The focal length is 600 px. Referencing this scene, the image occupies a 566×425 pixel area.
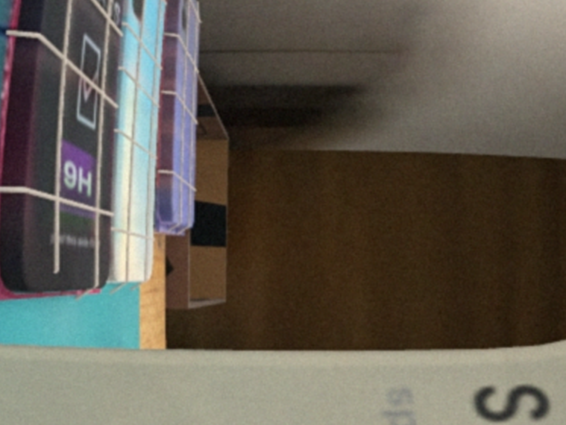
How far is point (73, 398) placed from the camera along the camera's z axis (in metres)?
0.110

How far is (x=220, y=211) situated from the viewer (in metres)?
0.736

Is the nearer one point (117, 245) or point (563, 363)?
point (563, 363)

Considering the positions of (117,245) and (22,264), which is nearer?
(22,264)

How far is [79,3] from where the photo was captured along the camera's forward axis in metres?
0.190

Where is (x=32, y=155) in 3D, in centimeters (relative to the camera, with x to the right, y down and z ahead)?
(-6.9, -1.7, 15.8)

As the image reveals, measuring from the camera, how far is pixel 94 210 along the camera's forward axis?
0.685 ft

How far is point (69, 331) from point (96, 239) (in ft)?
0.141

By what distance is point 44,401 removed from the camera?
10.9 centimetres

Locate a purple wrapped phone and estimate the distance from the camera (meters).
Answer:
(184, 163), 0.385 meters

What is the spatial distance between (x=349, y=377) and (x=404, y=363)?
1.2 cm

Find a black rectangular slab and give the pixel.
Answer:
(49, 81)

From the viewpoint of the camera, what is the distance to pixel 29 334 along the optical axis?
188 mm

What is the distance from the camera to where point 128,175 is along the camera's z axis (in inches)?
10.68

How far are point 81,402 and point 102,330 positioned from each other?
16.5cm

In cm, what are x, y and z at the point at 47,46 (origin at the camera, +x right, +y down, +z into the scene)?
(-6.9, -5.0, 16.5)

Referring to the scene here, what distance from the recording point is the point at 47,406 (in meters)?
0.108

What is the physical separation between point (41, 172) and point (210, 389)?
0.292 feet
